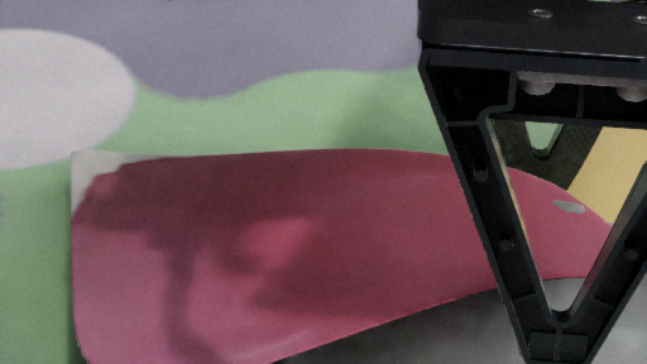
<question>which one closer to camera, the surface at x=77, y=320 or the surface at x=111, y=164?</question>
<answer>The surface at x=77, y=320 is the nearer one.</answer>
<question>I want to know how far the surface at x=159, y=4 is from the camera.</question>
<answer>Its depth is about 64.4 centimeters.</answer>
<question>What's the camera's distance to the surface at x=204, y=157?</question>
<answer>The surface at x=204, y=157 sits about 56.7 centimeters away.</answer>
